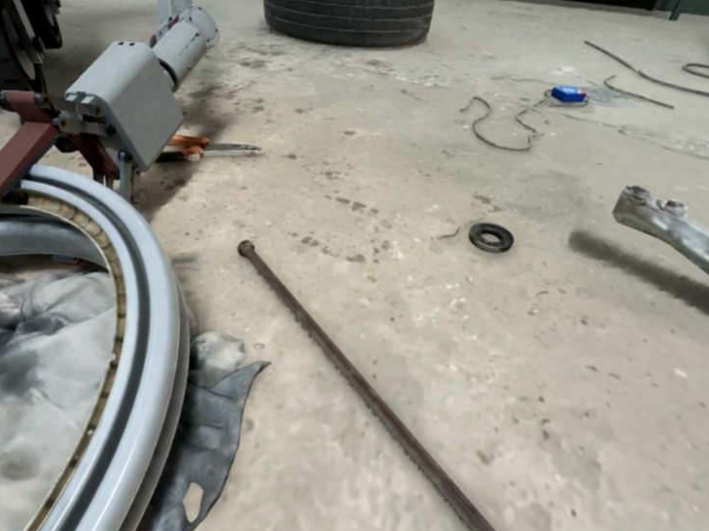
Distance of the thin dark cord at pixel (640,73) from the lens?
approx. 1034mm
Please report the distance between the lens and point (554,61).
approx. 1102mm
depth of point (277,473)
approx. 229mm
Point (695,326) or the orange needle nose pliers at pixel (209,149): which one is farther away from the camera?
the orange needle nose pliers at pixel (209,149)
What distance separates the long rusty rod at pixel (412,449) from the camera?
approx. 234mm
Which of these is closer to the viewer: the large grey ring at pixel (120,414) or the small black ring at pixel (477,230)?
the large grey ring
